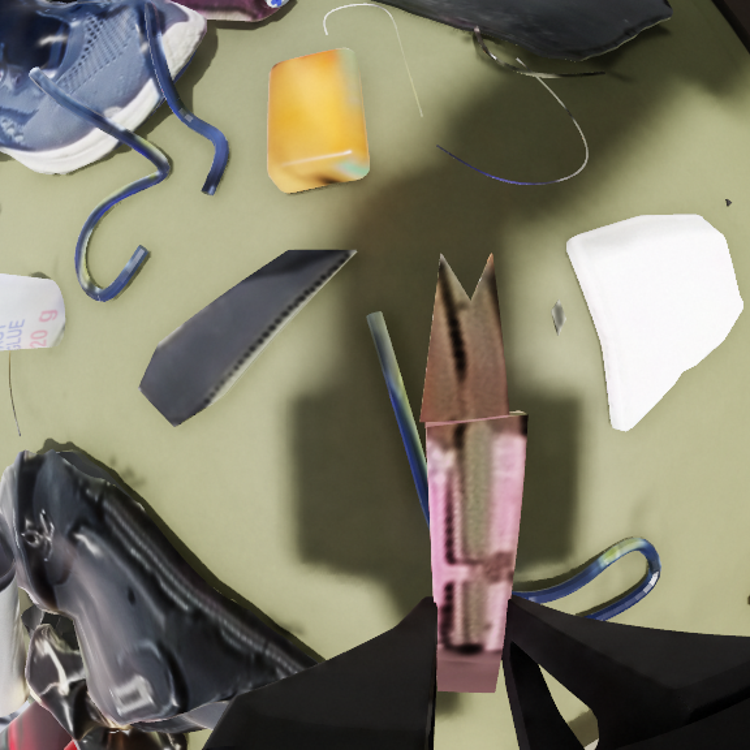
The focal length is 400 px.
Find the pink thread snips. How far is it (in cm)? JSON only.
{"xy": [468, 479], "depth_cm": 8.5}
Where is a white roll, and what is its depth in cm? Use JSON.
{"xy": [4, 565], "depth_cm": 12.9}
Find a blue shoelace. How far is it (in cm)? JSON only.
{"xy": [389, 357], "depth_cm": 14.8}
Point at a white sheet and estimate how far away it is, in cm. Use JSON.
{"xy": [685, 266], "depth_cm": 14.3}
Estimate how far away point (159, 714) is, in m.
0.10
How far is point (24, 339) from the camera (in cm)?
12.8
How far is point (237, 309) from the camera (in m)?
0.15
